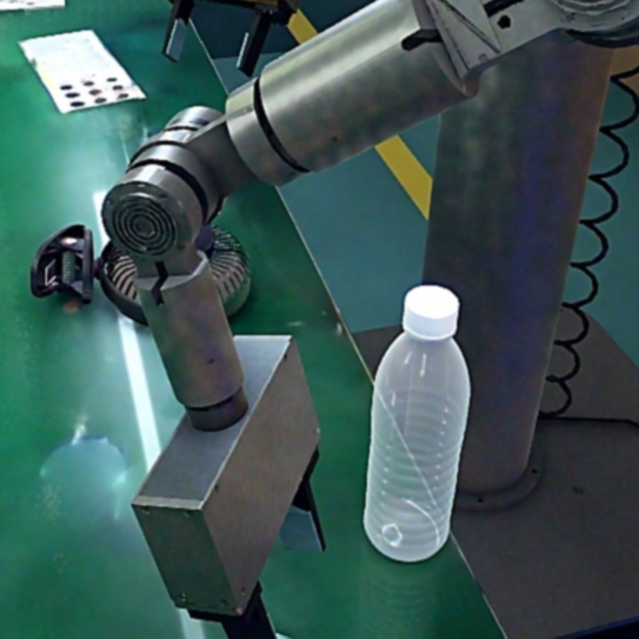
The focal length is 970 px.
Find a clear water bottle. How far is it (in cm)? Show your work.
Position in the image: (407, 449)
Edges: (371, 441), (459, 454)
Size in pixels = √((459 - 371)² + (454 - 441)²) = 89 px
Real size ≈ 6.2 cm
Depth = focal length × real size / size in pixels = 970 × 6.2 / 89 = 67.6 cm
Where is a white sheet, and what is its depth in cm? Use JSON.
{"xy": [94, 68], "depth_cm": 148.2}
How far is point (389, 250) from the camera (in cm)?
236.9
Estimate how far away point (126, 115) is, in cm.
135.6
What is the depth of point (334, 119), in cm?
46.0
